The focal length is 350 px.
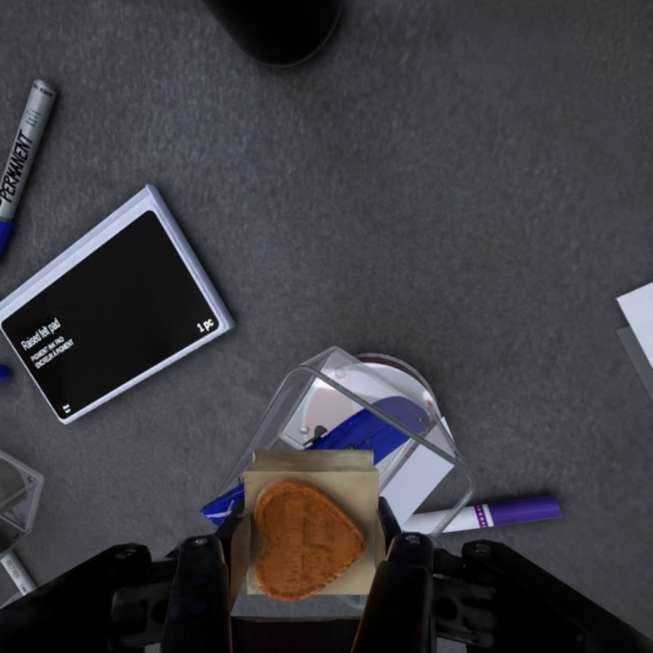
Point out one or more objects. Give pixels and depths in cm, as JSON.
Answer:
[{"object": "permanent marker", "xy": [20, 161], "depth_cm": 27.2}]

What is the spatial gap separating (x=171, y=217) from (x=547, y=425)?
0.313m

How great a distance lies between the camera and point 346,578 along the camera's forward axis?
13.5 cm

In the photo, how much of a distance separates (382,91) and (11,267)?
344 millimetres

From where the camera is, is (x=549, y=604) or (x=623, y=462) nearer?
(x=549, y=604)

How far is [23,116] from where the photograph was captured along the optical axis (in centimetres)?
26.2

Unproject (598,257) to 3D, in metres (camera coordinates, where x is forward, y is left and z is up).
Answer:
(0.217, -0.171, 0.043)

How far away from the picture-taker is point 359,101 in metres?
0.227

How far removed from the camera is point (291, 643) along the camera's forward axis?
2.66 inches

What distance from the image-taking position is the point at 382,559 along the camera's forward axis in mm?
115

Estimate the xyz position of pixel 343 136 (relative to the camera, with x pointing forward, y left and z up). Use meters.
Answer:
(0.233, -0.011, 0.128)

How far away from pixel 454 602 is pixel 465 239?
0.199m

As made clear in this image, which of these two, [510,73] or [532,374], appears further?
[532,374]

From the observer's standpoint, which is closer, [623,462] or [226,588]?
[226,588]

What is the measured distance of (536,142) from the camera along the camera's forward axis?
0.211 m

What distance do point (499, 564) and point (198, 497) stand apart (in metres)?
0.297

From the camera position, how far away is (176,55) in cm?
24.5

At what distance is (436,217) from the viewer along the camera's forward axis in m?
0.231
